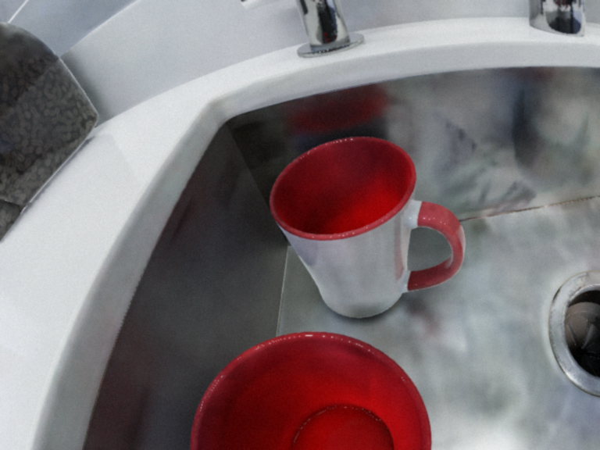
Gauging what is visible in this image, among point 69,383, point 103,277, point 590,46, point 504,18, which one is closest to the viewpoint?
point 69,383

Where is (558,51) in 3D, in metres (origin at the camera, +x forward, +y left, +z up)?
(0.138, -0.184, 0.123)

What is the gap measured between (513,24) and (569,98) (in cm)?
7.5

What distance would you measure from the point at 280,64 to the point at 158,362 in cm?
20.5

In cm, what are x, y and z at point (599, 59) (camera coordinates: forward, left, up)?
(12.9, -23.1, 12.7)

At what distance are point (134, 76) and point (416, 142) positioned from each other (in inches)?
11.26

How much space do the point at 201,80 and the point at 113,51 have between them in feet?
0.373

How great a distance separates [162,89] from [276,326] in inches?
10.31

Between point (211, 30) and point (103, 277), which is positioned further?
point (211, 30)

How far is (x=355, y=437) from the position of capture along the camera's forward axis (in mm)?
166

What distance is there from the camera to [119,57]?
251 mm

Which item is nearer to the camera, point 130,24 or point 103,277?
point 103,277

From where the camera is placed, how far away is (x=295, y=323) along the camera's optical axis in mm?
247

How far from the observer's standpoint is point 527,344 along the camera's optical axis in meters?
0.176

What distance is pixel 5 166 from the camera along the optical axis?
6.59 inches

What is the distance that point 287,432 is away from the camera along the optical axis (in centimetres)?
16.5

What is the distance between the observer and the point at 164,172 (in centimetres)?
14.0

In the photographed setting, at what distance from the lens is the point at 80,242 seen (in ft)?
0.364

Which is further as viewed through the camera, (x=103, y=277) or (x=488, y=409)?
(x=488, y=409)

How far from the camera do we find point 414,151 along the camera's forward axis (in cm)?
22.0

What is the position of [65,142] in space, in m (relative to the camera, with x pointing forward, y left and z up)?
(0.231, 0.229, 0.080)

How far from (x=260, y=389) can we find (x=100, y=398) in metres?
0.076

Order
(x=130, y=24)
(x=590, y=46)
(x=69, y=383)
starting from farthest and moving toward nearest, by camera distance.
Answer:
(x=130, y=24), (x=590, y=46), (x=69, y=383)
